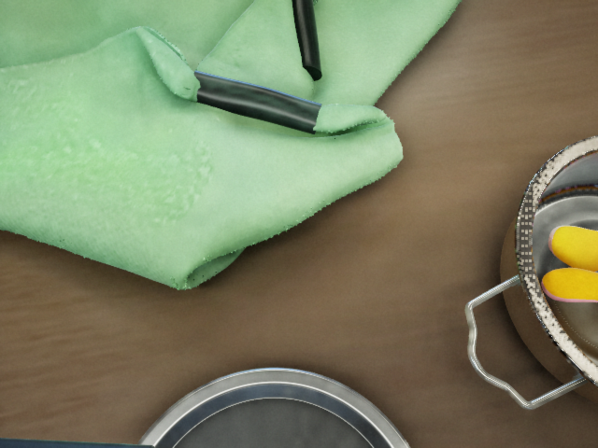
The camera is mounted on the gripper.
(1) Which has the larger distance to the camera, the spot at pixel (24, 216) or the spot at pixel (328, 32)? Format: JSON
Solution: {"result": "spot at pixel (328, 32)"}
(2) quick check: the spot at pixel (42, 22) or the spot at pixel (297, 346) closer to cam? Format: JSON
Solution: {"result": "spot at pixel (297, 346)"}
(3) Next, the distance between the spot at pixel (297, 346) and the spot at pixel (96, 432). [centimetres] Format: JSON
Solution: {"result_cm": 7.1}
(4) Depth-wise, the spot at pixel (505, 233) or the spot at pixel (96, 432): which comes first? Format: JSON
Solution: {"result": "spot at pixel (96, 432)"}
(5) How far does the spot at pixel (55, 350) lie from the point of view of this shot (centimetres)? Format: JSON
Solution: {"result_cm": 17.6}
